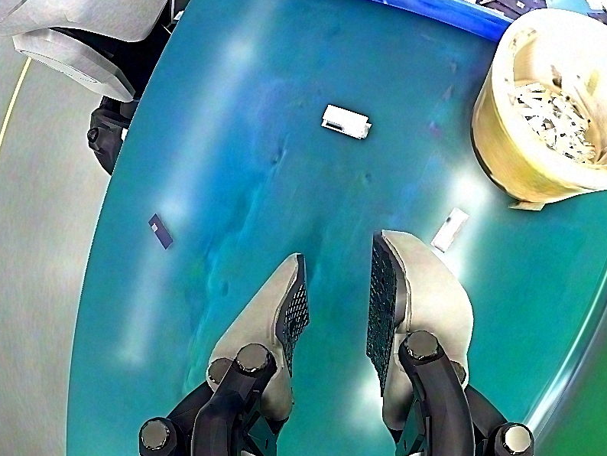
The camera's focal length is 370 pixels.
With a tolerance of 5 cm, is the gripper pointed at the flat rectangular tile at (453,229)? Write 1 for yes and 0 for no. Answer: 0
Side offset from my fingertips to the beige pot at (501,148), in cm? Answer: 9.4 cm right
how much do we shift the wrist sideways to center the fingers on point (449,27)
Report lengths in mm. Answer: 89 mm right
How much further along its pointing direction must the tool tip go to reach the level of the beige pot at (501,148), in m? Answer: 0.091 m
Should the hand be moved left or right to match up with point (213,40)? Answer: left
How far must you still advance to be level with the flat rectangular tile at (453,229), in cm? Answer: 10.7 cm
